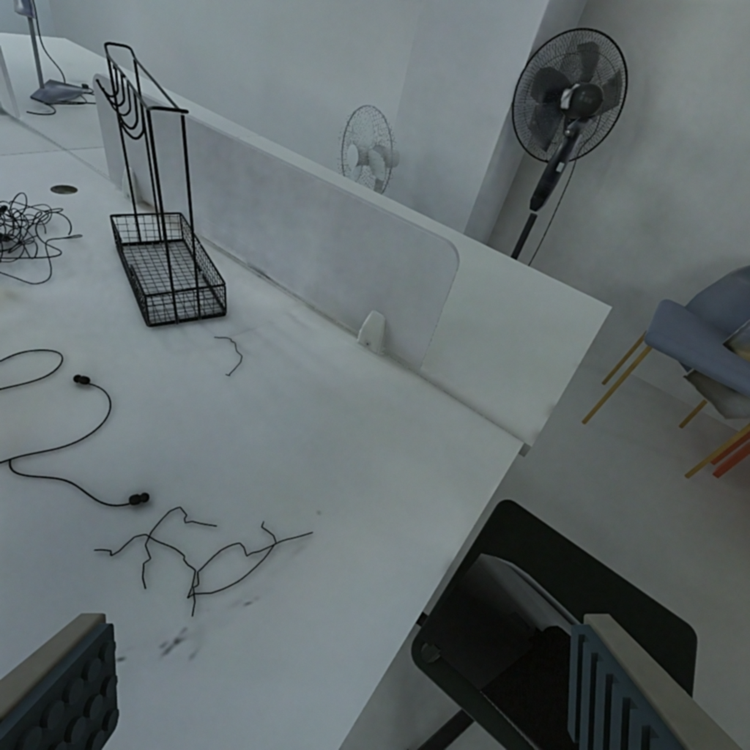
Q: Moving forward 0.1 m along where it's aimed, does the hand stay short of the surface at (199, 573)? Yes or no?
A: Yes.
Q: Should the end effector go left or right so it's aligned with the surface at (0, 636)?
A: Left.
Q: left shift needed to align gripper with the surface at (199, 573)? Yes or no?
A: Yes.
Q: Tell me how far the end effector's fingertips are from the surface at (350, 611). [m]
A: 0.362 m.
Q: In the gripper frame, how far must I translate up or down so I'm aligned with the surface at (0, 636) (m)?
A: Down: 0.172 m.
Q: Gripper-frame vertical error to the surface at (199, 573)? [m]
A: Down: 0.157 m.
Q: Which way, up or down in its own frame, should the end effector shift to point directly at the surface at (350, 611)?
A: Down.
